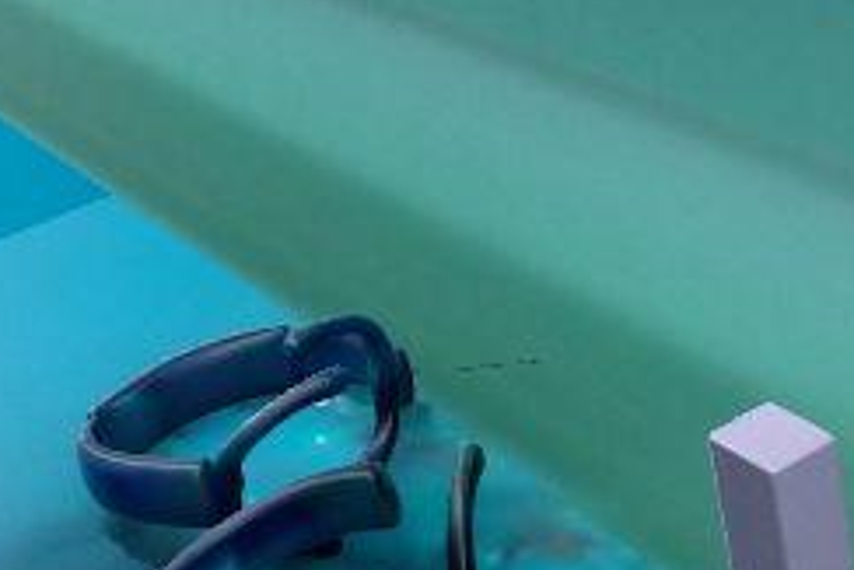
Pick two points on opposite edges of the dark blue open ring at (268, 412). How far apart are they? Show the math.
Physical size ≈ 15.4 cm
Endpoints: (84, 480), (408, 361)
Size in the image = √((408 − 84)² + (480 − 361)²) = 345 px
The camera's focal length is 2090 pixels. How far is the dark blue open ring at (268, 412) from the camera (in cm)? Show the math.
Depth = focal length × physical size / size in the image = 2090 × 15.4 / 345 = 93.3 cm
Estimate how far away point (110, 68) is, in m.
1.58
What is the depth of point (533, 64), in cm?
142.1
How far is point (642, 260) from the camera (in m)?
1.12
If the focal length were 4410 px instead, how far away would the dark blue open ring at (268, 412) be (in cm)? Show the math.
Depth = focal length × physical size / size in the image = 4410 × 15.4 / 345 = 196.9 cm
